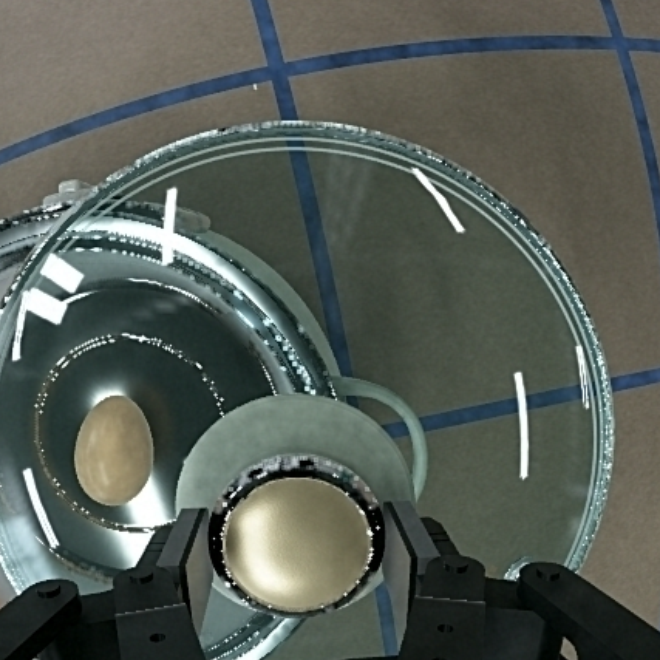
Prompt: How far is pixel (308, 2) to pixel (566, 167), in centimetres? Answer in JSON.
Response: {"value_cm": 19.6}

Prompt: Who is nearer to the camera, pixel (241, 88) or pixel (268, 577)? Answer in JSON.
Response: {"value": "pixel (268, 577)"}

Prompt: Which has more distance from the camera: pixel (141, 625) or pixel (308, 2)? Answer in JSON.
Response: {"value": "pixel (308, 2)"}

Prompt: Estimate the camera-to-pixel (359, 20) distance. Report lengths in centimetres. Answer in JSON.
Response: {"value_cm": 35.1}

